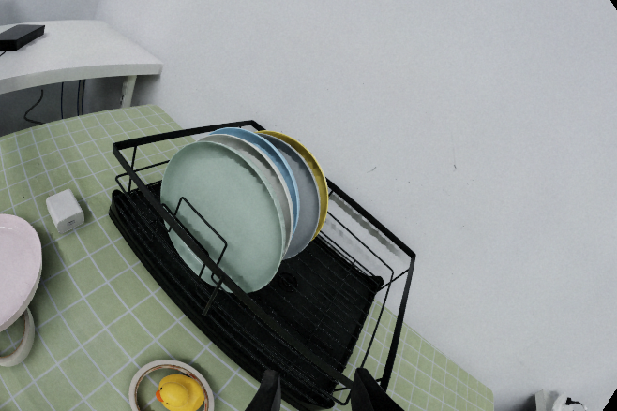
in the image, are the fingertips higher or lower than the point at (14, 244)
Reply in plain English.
In the image, the fingertips appear lower than the point at (14, 244).

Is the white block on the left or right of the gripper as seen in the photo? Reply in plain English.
To reach the white block, the hand has to go left.

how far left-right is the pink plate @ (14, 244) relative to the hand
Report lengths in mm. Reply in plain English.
Centering the tool tip on the pink plate @ (14, 244) calls for a sideways translation of 365 mm to the left.

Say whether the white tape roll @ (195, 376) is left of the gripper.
yes

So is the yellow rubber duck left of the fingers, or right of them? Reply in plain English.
To grasp the yellow rubber duck, the jaws have to slide left.

